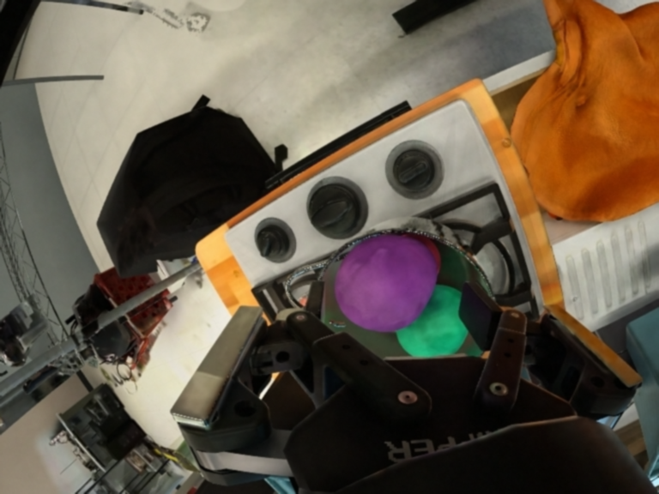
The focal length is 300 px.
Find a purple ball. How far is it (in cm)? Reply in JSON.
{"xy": [395, 280], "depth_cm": 16.1}
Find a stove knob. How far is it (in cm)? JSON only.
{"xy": [337, 207], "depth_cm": 25.5}
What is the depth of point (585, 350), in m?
0.08
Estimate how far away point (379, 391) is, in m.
0.07
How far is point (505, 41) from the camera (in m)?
0.58
